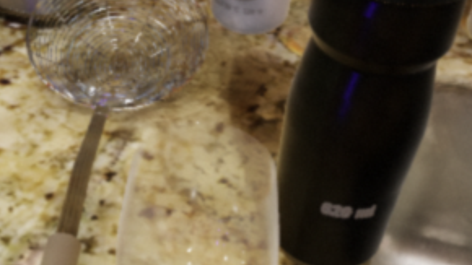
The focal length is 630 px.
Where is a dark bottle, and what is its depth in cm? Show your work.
Location: (354, 99)
Edge pixels: (285, 109), (421, 141)
Apparent span = √((421 - 285)² + (141 - 109)²) = 140 px
True span ≈ 6.8 cm
Depth = focal length × true span / apparent span = 630 × 6.8 / 140 = 30.6 cm
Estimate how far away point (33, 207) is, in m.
0.406
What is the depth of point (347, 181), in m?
0.315
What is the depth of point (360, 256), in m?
0.359
